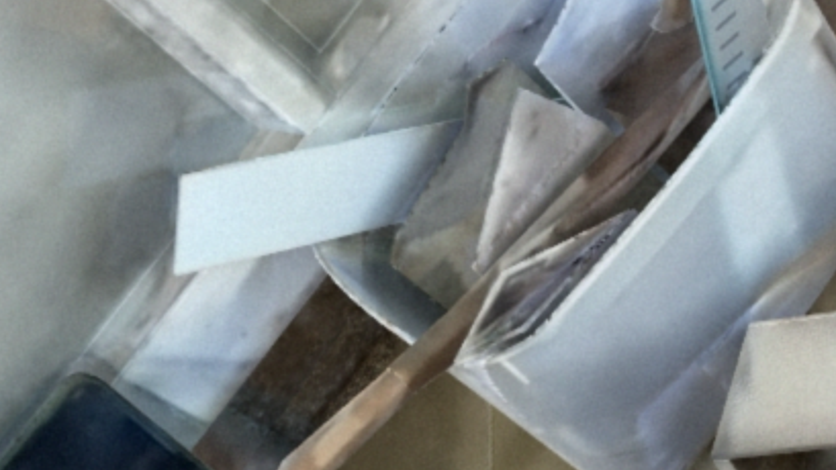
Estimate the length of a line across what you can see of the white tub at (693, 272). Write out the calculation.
Real size ≈ 16.9 cm
Opposite edges: (551, 450), (835, 38)
Apparent size = √((835 − 551)² + (450 − 38)²) = 500 px
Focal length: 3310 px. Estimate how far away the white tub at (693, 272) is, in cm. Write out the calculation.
Depth = focal length × real size ÷ apparent size = 3310 × 16.9 ÷ 500 = 111.9 cm
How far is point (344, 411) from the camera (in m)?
1.056
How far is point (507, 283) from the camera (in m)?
1.088
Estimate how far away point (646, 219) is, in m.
1.081
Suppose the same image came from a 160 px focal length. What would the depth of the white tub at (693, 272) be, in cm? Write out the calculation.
Depth = focal length × real size ÷ apparent size = 160 × 16.9 ÷ 500 = 5.4 cm
